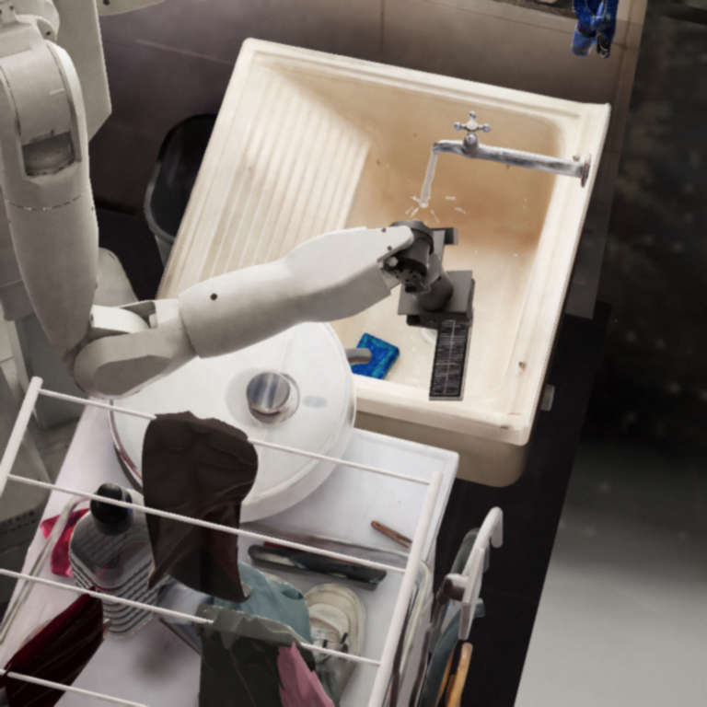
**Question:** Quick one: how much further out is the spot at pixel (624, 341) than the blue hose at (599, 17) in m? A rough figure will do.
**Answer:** 1.3

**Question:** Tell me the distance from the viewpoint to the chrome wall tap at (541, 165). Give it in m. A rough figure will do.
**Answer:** 3.6

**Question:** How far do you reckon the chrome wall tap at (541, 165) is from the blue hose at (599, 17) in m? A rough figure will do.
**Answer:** 0.2

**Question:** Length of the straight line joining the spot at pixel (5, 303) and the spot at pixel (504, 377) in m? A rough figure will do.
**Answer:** 0.8

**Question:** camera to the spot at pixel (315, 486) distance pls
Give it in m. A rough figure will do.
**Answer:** 3.5

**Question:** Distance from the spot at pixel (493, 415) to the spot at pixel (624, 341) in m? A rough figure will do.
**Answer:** 1.2

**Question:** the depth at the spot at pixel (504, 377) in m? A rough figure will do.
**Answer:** 3.7

